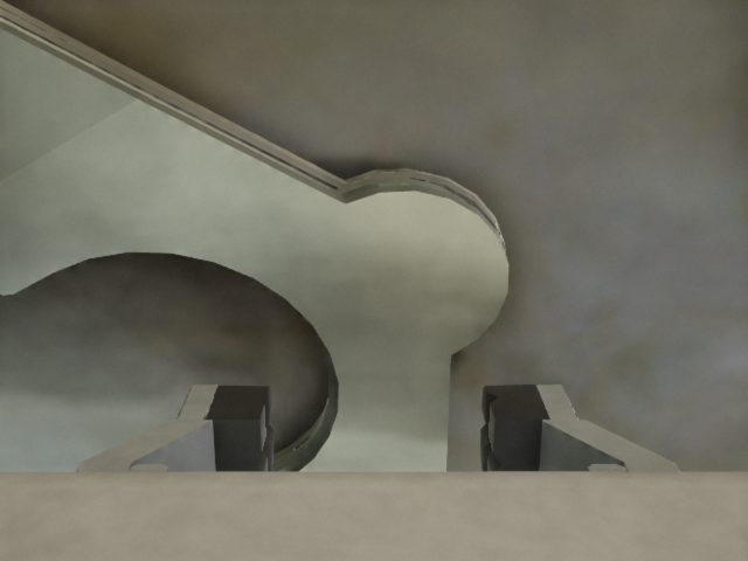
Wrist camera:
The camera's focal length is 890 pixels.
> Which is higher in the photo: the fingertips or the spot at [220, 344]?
The spot at [220, 344].
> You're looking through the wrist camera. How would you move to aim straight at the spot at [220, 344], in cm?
Left 3.1 cm; up 1.1 cm.
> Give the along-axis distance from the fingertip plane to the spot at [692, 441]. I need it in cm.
1.7 cm.
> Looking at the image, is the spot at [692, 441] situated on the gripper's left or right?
Right.
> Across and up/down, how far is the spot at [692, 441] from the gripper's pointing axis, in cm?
Right 6.9 cm; down 1.5 cm.
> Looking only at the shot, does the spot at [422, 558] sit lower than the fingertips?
Yes.
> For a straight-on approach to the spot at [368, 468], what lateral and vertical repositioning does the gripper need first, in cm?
Left 0.2 cm; down 1.5 cm.
